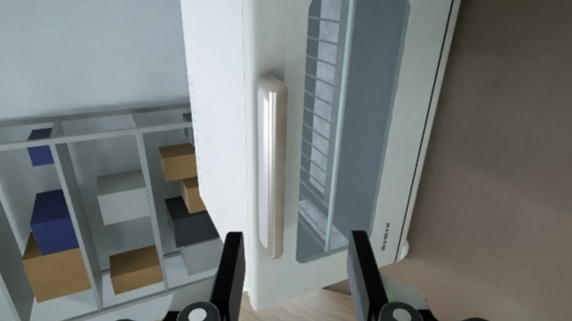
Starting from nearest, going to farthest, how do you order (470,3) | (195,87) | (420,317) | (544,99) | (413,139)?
(420,317)
(544,99)
(470,3)
(413,139)
(195,87)

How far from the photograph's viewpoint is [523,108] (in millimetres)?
260

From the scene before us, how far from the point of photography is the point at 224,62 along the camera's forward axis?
281mm

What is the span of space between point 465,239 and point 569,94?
14.9cm

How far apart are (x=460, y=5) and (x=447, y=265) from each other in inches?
9.37

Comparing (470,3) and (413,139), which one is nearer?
(470,3)

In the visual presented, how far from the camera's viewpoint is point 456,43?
0.991ft

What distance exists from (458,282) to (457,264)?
0.063 feet

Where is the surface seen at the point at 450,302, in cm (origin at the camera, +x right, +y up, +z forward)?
(16.5, -14.3, 35.2)

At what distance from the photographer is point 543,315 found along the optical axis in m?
0.269

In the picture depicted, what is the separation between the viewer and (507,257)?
0.289 meters

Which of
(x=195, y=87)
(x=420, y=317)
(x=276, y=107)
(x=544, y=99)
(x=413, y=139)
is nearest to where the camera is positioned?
(x=420, y=317)

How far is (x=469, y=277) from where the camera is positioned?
0.327m

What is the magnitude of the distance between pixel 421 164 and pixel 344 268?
0.129 meters

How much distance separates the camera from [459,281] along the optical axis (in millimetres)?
338

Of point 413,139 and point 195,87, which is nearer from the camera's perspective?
point 413,139

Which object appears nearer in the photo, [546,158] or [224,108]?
[546,158]

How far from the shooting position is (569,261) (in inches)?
9.70

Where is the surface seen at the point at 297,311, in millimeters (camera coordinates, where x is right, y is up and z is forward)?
(17, -214, 496)

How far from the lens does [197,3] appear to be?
0.327 meters

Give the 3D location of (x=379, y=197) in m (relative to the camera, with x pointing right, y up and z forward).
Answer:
(0.088, -0.035, 0.337)

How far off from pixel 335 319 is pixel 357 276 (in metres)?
0.337

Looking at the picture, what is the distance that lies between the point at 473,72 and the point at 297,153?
159 mm
